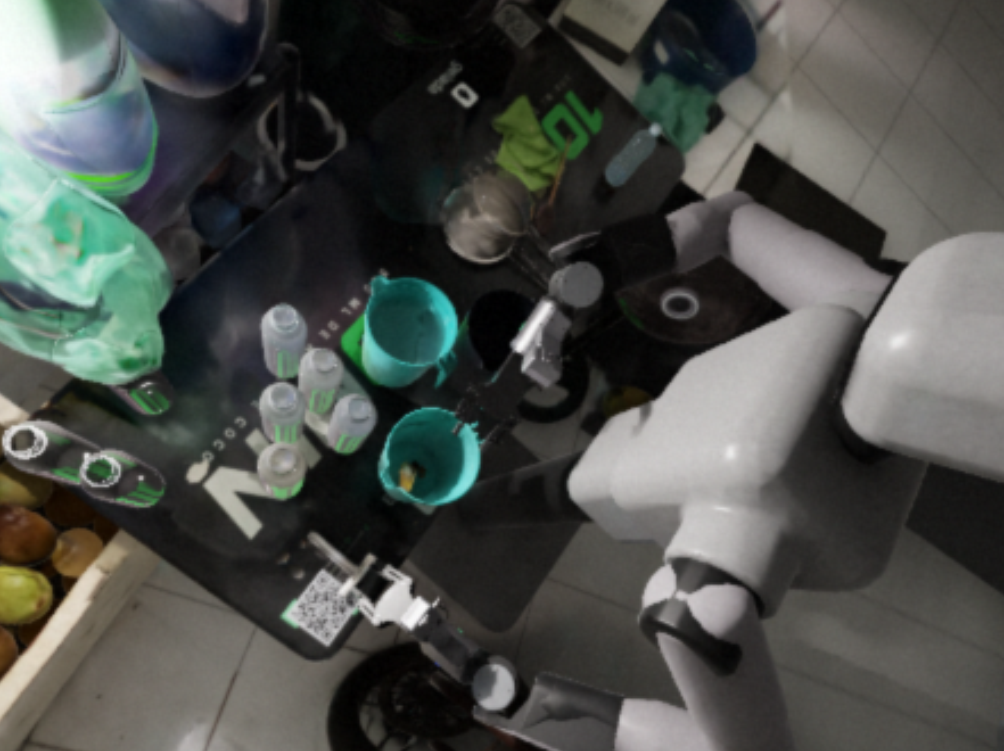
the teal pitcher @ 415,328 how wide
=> 163mm
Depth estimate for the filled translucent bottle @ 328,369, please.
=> 736mm
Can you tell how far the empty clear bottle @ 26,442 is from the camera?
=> 681mm
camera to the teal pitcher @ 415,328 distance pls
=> 875mm
